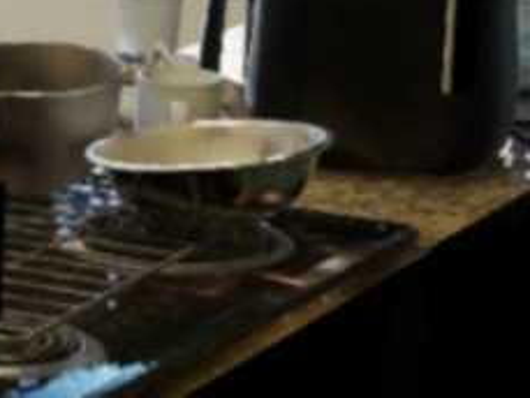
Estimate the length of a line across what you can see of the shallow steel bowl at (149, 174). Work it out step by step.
Real span ≈ 19.9 cm
Edges: (107, 174), (311, 174)
Apparent span = 311 − 107 = 204 px
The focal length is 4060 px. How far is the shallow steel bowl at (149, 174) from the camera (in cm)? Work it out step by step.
Distance = focal length × real span ÷ apparent span = 4060 × 19.9 ÷ 204 = 396.0 cm
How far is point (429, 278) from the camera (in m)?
4.087
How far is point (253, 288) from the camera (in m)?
3.855
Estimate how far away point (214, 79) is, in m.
4.279
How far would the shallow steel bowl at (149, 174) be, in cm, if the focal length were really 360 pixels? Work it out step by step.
Distance = focal length × real span ÷ apparent span = 360 × 19.9 ÷ 204 = 35.1 cm
